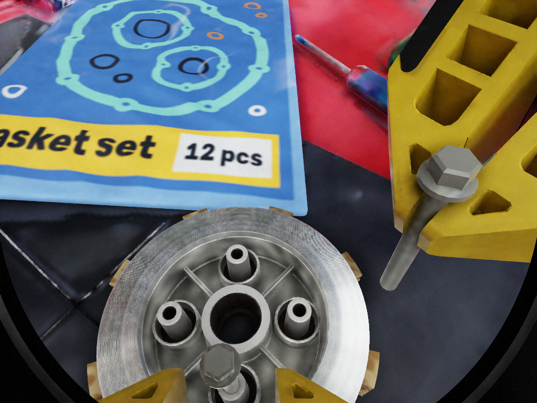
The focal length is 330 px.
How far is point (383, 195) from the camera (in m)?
0.212
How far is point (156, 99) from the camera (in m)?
0.270
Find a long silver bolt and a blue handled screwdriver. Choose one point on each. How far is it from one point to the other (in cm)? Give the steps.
Long silver bolt: at (225, 374), depth ≈ 8.7 cm
Blue handled screwdriver: at (363, 86), depth ≈ 26.5 cm
Gap in the image plane ≈ 16.3 cm
Depth gap = 26.5 - 8.7 = 17.8 cm
Total distance = √(gap in the image plane² + depth gap²) = √(16.3² + 17.8²) = 24.1 cm
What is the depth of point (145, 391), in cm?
8.8
